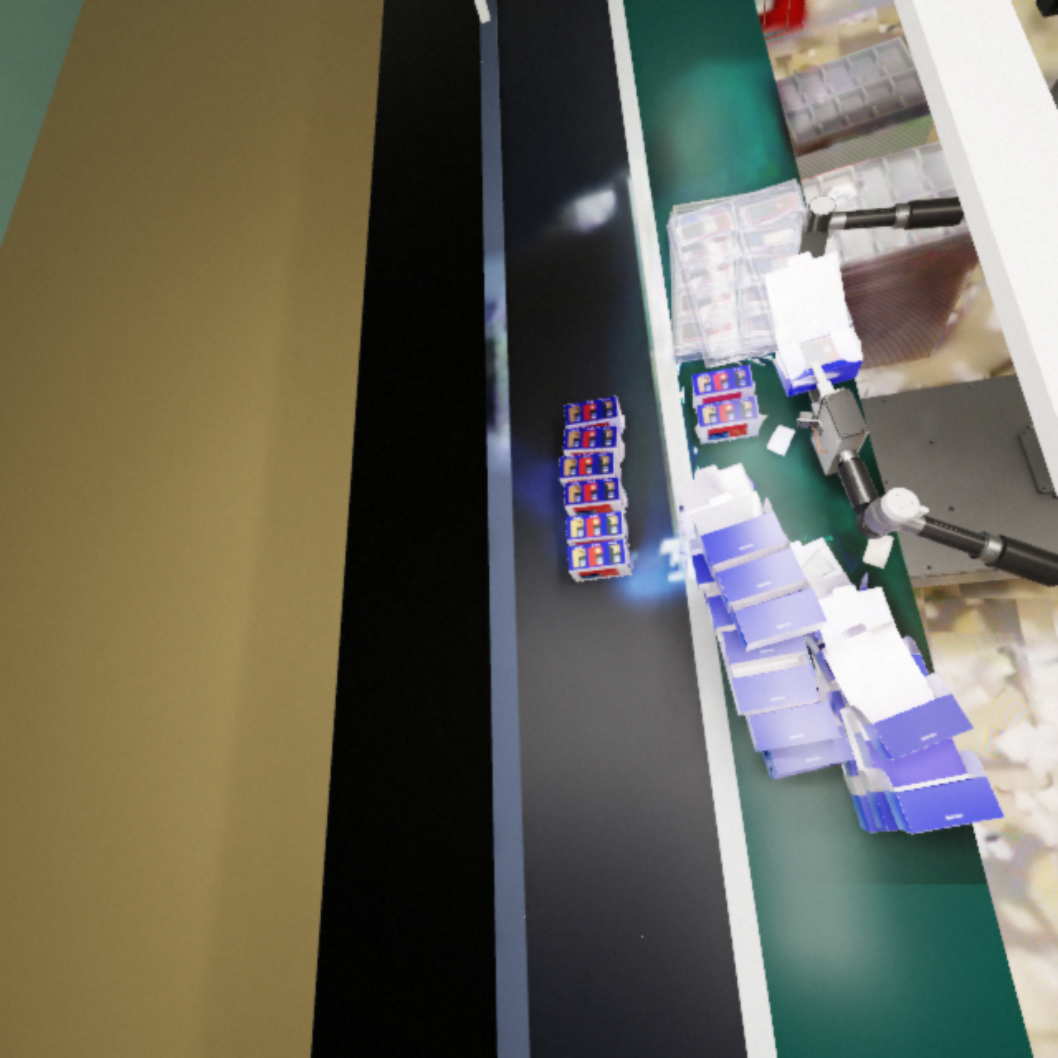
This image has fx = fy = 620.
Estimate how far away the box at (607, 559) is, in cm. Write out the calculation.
True size ≈ 14.4 cm
Edges: (569, 564), (633, 556)
Apparent size = sqrt((633 - 569)^2 + (564 - 556)^2) = 64 px
Distance from the camera = focal length * true size / apparent size = 620 * 14.4 / 64 = 139.5 cm
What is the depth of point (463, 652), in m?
1.403
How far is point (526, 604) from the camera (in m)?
1.405
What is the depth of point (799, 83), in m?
2.152
